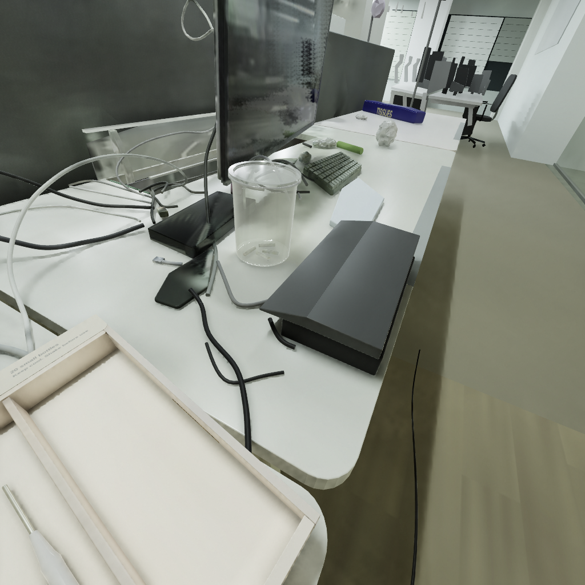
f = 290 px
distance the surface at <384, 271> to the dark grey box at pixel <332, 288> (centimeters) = 9.6
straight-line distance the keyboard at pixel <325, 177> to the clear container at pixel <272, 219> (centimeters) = 47.0
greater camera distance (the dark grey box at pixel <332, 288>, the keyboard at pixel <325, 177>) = keyboard
